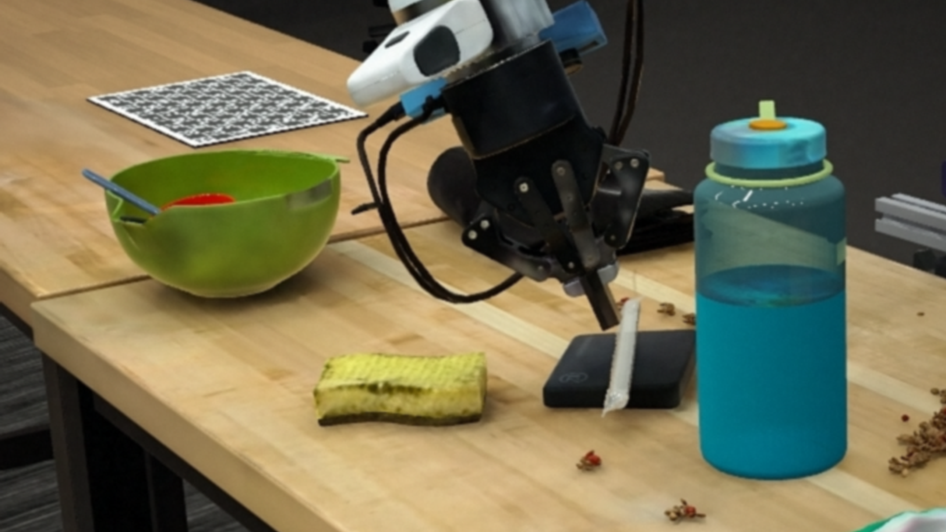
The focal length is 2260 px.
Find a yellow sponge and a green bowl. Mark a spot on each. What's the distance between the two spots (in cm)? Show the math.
Yellow sponge: at (434, 391), depth ~ 148.8 cm
Green bowl: at (246, 245), depth ~ 173.9 cm
Offset across the image ~ 18.8 cm
Depth offset = 173.9 - 148.8 = 25.1 cm
Total distance = sqrt(offset across the image**2 + depth offset**2) = sqrt(18.8**2 + 25.1**2) = 31.4 cm
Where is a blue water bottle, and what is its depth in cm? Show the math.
Pixel: (769, 397)
Edges: (768, 169), (774, 480)
Size in pixels = sqrt((774 - 768)**2 + (480 - 169)**2) = 311 px
Actual size ~ 19.0 cm
Depth = focal length * actual size / size in pixels = 2260 * 19.0 / 311 = 138.1 cm
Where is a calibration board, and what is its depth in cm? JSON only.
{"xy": [223, 115], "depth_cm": 241.8}
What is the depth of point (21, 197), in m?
2.14
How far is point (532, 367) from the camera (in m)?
1.60
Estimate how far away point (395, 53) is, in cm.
131.1
